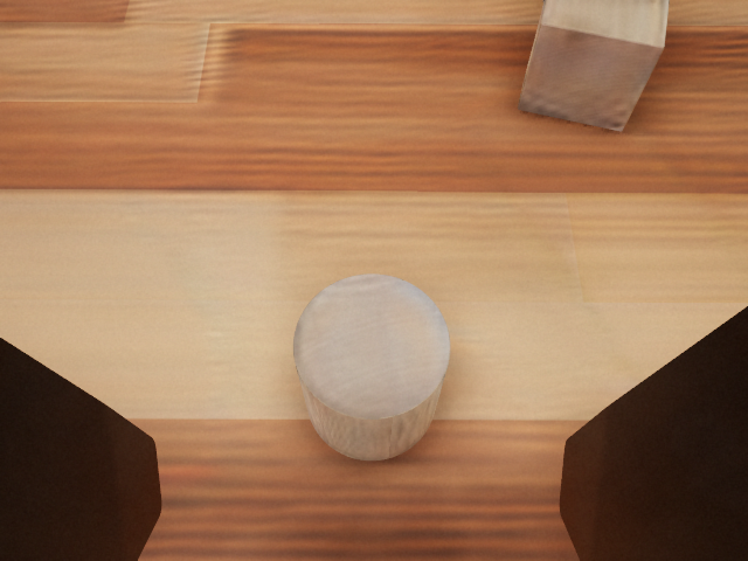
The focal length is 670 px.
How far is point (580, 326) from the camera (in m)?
0.154
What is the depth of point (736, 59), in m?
0.195
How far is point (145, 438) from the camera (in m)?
0.089
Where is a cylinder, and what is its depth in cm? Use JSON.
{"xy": [352, 337], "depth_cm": 11.9}
